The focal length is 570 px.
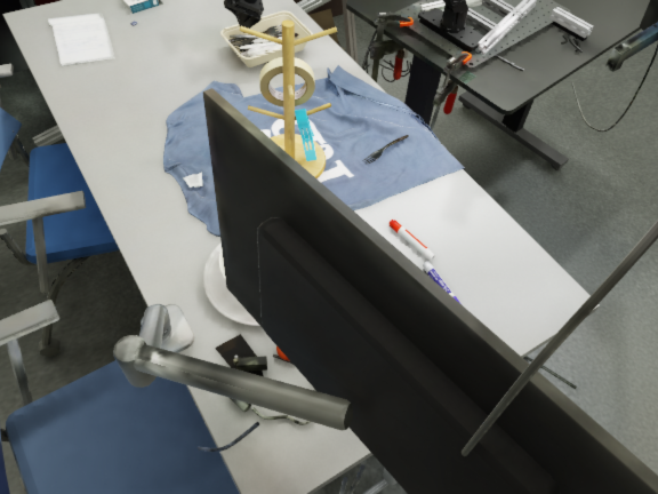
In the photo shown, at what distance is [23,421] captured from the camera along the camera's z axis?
1215mm

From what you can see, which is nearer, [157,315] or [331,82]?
[157,315]

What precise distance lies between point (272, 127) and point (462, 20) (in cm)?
59.0

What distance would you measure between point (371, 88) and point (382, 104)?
0.199 feet

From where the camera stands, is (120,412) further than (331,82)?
No

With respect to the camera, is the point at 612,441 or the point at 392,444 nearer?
the point at 612,441

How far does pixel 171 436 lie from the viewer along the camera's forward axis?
1207 mm

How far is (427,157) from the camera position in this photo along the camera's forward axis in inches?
52.61

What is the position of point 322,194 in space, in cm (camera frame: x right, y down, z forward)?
(-0.6, -4.9, 53.7)

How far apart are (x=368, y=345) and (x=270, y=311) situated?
0.664 ft

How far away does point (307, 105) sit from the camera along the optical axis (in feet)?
4.682

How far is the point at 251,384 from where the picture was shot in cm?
65.0

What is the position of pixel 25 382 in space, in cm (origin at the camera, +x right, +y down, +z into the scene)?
(-65.8, 29.4, 125.2)

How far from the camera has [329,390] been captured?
2.236 feet

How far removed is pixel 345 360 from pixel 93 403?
2.821ft

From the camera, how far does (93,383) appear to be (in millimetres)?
1270

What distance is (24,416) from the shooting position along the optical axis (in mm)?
1220
